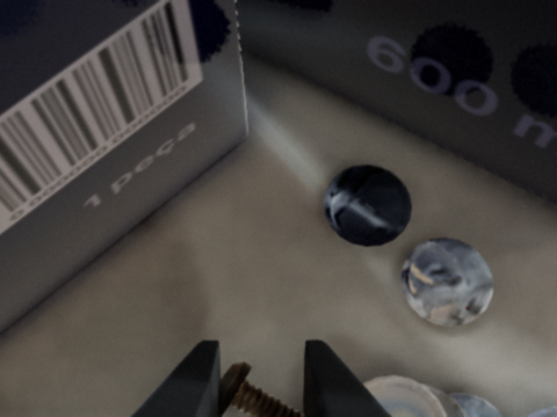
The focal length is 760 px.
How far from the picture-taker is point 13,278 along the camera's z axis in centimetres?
15.3

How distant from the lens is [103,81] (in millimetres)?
124

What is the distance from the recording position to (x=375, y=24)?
6.13 inches

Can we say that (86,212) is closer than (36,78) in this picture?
No

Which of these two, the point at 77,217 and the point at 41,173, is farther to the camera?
the point at 77,217

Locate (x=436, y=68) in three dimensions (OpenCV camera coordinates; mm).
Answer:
(33, -29, 157)

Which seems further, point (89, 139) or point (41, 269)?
point (41, 269)

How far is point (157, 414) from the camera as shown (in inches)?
3.42

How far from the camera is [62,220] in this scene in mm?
150

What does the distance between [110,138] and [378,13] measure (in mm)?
58

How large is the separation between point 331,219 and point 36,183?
0.070 meters

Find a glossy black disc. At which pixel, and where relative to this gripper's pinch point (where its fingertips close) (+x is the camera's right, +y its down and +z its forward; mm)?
(371, 190), offset (25, -31, 57)

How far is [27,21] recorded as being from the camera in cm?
10.1

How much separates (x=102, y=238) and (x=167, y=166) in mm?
22

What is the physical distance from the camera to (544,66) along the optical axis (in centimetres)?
13.9

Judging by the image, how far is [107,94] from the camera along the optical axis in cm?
12.8

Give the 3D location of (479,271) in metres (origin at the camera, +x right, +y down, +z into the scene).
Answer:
(0.045, 0.014, 0.173)

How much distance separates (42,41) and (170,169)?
6.4cm
